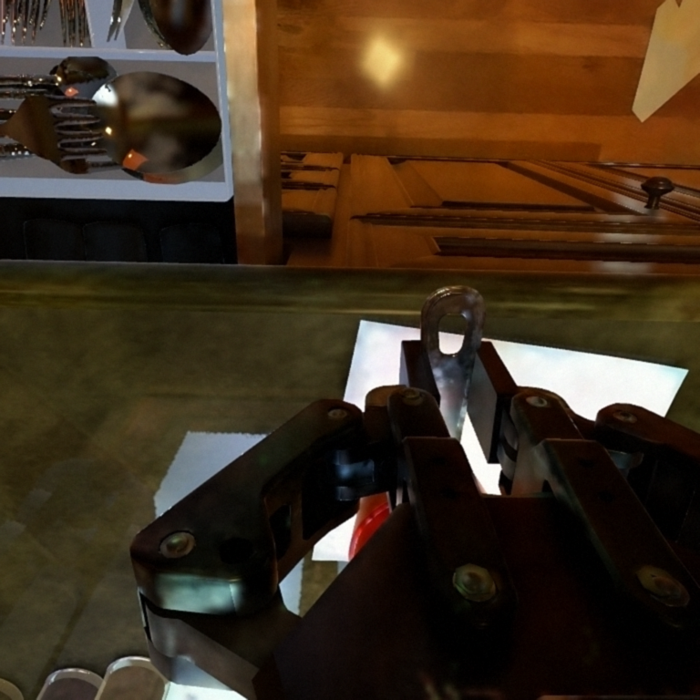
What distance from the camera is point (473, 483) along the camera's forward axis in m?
0.09

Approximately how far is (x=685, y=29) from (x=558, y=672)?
1.25 metres

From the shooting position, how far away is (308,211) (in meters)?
0.45

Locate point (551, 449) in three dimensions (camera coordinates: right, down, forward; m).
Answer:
(0.039, 0.019, 0.101)

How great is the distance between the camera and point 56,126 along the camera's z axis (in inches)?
12.48

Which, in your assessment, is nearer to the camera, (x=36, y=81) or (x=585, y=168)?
(x=36, y=81)

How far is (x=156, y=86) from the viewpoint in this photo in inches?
12.03

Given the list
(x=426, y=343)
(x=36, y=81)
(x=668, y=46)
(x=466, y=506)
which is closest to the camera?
(x=466, y=506)

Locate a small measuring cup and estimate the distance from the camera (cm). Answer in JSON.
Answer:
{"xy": [456, 367], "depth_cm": 16.0}

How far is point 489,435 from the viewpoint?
0.461ft

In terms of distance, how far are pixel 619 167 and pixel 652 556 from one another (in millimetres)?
950

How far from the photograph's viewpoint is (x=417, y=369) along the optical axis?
0.15 metres

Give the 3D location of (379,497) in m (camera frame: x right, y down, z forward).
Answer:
(0.011, 0.053, 0.190)

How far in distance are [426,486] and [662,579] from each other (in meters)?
0.04

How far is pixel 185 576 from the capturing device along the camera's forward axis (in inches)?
3.07

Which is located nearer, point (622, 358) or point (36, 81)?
point (622, 358)

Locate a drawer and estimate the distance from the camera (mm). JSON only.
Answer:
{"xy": [252, 122], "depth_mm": 292}

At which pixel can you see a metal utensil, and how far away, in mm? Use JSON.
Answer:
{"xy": [36, 109], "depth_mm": 315}

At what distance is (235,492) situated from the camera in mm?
95

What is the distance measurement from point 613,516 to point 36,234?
0.41 meters
